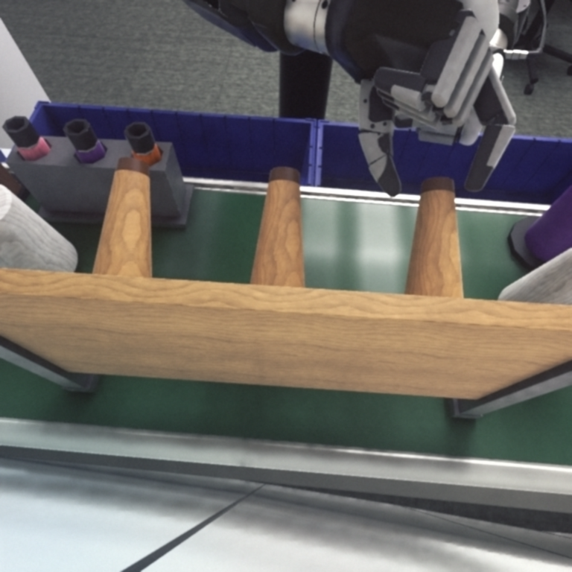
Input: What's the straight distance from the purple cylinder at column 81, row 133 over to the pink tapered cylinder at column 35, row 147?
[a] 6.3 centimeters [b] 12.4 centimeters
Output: a
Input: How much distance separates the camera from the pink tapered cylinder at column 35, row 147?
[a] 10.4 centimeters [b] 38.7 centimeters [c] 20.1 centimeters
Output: b
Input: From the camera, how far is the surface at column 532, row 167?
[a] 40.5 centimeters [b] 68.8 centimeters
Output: b
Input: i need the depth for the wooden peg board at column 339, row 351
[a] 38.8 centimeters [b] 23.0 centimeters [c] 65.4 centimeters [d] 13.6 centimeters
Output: b
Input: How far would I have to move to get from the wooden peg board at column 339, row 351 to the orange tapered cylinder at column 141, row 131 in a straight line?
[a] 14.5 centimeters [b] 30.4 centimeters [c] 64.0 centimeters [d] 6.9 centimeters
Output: b
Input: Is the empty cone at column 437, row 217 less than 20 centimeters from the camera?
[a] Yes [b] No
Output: b
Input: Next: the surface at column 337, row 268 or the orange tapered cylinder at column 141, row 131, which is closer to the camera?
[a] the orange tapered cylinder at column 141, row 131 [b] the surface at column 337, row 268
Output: a
